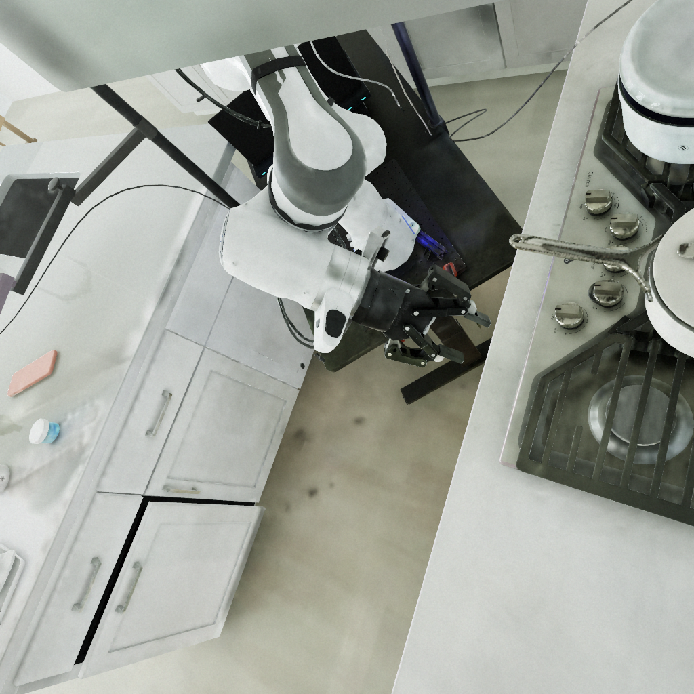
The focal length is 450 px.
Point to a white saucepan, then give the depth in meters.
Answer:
[661, 316], 0.600 meters

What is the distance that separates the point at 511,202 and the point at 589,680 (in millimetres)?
1759

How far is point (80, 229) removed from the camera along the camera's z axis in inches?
66.33

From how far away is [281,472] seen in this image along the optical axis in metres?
2.05

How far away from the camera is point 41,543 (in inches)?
47.98

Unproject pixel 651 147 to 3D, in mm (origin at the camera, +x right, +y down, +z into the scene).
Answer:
(486, -319, 726)

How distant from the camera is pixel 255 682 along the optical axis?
5.876 feet

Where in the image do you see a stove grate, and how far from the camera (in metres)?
[627, 495], 0.628 metres

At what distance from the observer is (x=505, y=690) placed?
65.8 cm

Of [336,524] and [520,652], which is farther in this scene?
[336,524]

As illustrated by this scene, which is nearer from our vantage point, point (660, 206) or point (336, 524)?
point (660, 206)

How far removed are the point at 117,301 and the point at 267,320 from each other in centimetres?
53.2

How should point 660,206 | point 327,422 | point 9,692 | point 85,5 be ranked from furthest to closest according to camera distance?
1. point 327,422
2. point 9,692
3. point 660,206
4. point 85,5

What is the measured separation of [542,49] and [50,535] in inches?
97.97

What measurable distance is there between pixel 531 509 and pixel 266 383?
126.0 cm

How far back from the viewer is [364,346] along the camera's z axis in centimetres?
119.2

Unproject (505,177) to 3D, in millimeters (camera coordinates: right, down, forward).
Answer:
(704, -752, 2013)

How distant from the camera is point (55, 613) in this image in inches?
49.51

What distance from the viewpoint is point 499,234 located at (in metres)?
1.11
